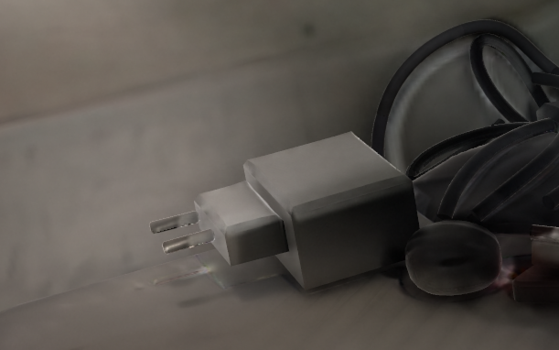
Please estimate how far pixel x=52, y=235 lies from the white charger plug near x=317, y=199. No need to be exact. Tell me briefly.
roughly 0.11 m
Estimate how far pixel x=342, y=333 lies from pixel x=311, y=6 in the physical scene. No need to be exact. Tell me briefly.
Somewhere around 0.14 m.
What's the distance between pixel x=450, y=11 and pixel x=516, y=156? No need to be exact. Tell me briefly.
About 0.08 m, straight-line.
